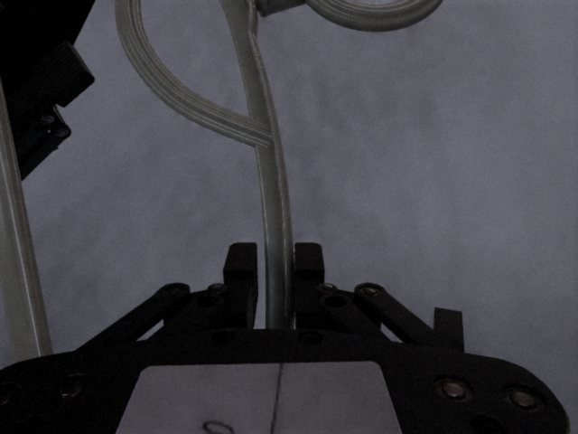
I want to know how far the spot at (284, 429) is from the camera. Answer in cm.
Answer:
6.1 centimeters
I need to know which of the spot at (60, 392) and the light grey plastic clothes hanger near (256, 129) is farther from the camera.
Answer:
the light grey plastic clothes hanger near (256, 129)
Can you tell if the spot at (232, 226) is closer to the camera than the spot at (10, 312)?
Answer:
nope
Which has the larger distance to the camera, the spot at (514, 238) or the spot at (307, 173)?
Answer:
the spot at (307, 173)
